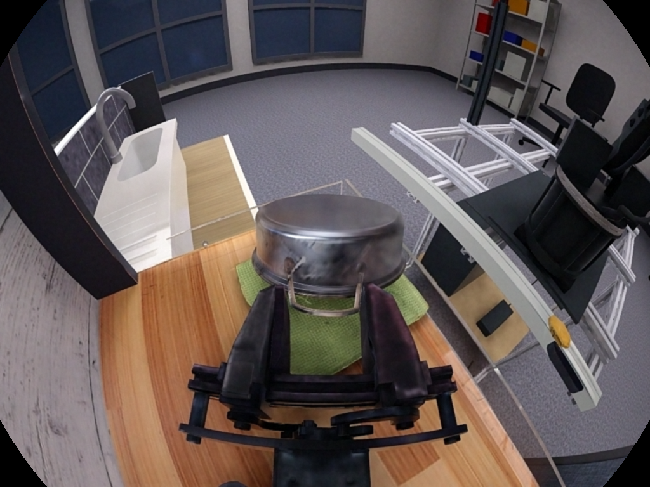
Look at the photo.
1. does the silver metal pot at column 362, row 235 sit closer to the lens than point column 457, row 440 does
Nope.
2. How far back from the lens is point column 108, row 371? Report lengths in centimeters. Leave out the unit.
12
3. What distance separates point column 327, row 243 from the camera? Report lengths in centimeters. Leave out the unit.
11
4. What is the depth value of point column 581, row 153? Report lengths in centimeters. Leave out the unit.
13
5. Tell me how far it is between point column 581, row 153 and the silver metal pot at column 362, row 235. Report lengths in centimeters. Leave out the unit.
21
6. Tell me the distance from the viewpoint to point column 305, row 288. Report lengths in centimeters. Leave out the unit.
12
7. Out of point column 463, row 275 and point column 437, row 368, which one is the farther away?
point column 463, row 275
